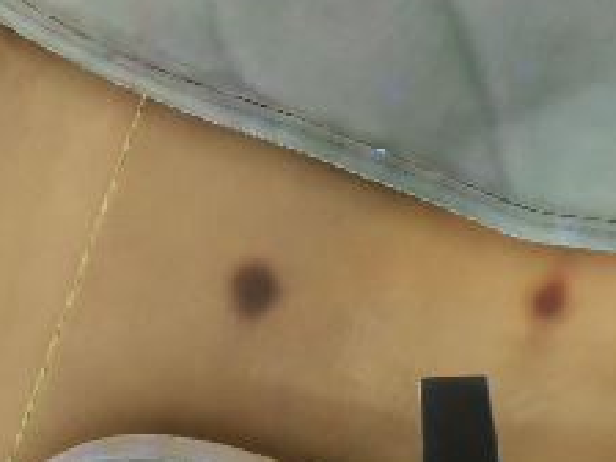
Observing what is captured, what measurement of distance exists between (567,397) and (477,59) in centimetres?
9.3

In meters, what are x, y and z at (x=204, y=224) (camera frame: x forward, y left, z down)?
(0.421, 0.027, -0.002)

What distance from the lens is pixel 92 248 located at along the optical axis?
42.5 centimetres

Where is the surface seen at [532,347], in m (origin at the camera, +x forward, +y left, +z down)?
(0.419, -0.059, 0.031)

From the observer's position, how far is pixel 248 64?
0.405m

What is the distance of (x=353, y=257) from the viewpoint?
41.9 cm

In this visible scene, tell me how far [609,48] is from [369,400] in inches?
4.36

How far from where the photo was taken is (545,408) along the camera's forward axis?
16.56 inches

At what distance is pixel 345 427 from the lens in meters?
0.426

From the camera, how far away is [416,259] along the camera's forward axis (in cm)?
41.8

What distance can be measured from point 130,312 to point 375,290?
0.214 feet

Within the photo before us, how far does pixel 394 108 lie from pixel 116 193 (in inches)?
3.03

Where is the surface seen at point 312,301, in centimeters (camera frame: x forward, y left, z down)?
(42.2, -0.1, 1.8)

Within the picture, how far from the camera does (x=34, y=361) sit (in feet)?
1.412

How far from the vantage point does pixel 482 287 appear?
16.44 inches

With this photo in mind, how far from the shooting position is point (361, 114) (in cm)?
40.4
